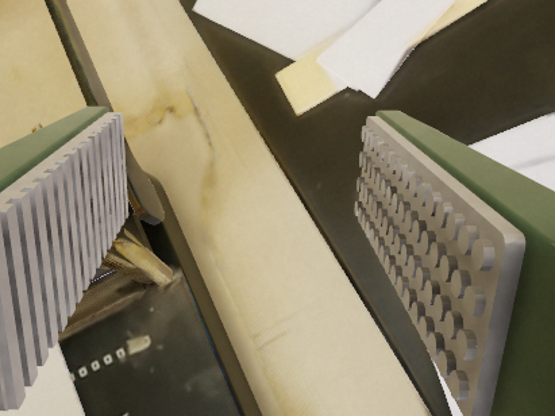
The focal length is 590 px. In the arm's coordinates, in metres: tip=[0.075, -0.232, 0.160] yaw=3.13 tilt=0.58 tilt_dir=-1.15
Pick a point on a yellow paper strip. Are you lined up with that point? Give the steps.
Yellow paper strip: at (301, 76)
Where the gripper would land: (344, 267)
Error right in the image ≈ -0.023 m
Error up in the image ≈ 0.116 m
Image right, in the arm's axes = (cos(yaw), sin(yaw)) = (cos(3.13), sin(3.13)) = (-1.000, 0.012)
Image up, in the arm's axes = (-sin(yaw), cos(yaw)) = (-0.012, -1.000)
Move = error right · image right + error up · image up = -0.023 · (-1.000, 0.012) + 0.116 · (-0.012, -1.000) = (0.022, -0.116) m
New position = tip + move = (0.075, -0.232) + (0.022, -0.116) = (0.097, -0.348) m
Length of the move = √(0.022² + (-0.116)²) = 0.118 m
Lined up (within 0.02 m)? 0.118 ≥ 0.02, so no
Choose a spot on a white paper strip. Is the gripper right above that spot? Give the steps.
White paper strip: at (382, 38)
Where the gripper would land: (344, 267)
Error right in the image ≈ 0.023 m
Error up in the image ≈ 0.131 m
Image right, in the arm's axes = (cos(yaw), sin(yaw)) = (cos(3.13), sin(3.13)) = (-1.000, 0.012)
Image up, in the arm's axes = (-sin(yaw), cos(yaw)) = (-0.012, -1.000)
Move = error right · image right + error up · image up = 0.023 · (-1.000, 0.012) + 0.131 · (-0.012, -1.000) = (-0.025, -0.131) m
New position = tip + move = (0.075, -0.232) + (-0.025, -0.131) = (0.050, -0.363) m
Length of the move = √((-0.025)² + (-0.131)²) = 0.133 m
Lined up (within 0.02 m)? 0.133 ≥ 0.02, so no
